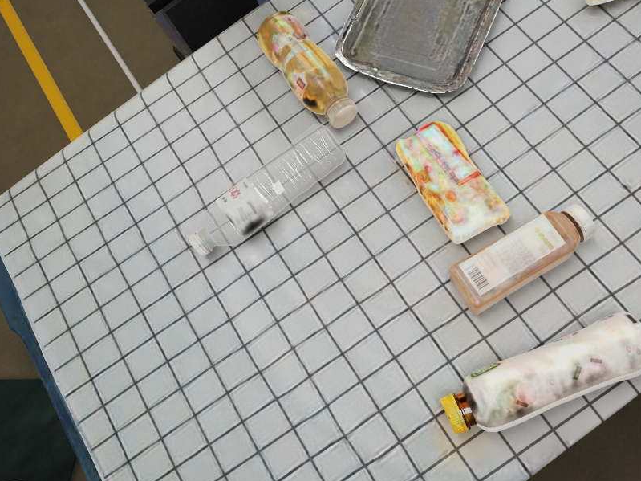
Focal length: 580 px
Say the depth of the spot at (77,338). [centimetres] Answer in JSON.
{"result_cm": 75.5}
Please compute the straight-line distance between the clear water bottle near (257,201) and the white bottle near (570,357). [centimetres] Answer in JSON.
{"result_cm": 38.2}
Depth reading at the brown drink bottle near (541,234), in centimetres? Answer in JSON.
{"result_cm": 61.7}
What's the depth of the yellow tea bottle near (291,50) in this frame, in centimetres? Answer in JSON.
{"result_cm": 74.6}
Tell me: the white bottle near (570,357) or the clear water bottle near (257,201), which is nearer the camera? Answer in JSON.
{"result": "white bottle"}
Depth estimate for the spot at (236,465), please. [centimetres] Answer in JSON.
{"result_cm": 66.4}
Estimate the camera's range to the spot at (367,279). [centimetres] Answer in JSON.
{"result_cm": 69.8}
